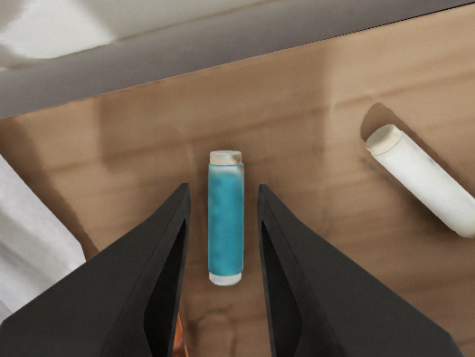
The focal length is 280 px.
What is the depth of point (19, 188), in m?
0.131
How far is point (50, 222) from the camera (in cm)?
13.2
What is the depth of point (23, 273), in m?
0.118
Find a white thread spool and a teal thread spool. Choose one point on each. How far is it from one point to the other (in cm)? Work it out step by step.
White thread spool: at (470, 221), depth ≈ 11.6 cm
Teal thread spool: at (228, 200), depth ≈ 11.8 cm
Gap across the image ≈ 10.2 cm
Depth gap = 11.8 − 11.6 = 0.2 cm
Total distance = √(gap across the image² + depth gap²) = √(10.2² + 0.2²) = 10.2 cm
